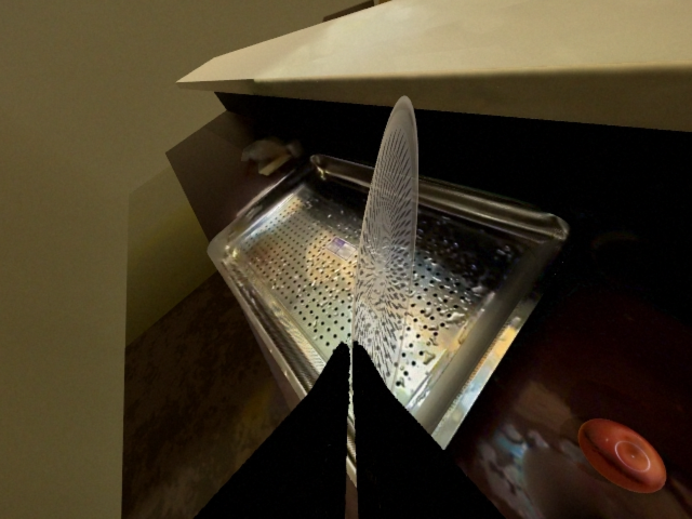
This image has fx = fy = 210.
[request] Could you check if the round patterned plate at pixel x=385, y=343 is closer to the camera than 40 centimetres?
[reply] Yes.
[request] Using depth, how far is point x=454, y=384 from the round patterned plate at pixel x=385, y=343?
[reply] Straight line: 10.9 centimetres.
[request] Find the distance between point x=442, y=380 and the camera.
[reply] I'd say 25.5 centimetres.
[request] How distant is point x=442, y=380 from point x=427, y=396?
[reply] Around 2.6 centimetres.
[request] Check which of point x=427, y=396 and point x=442, y=234 is farther from the camera.
[reply] It's point x=442, y=234.
[request] For point x=488, y=236 and point x=283, y=303, which is farther from the camera?
[reply] I'd go with point x=283, y=303.
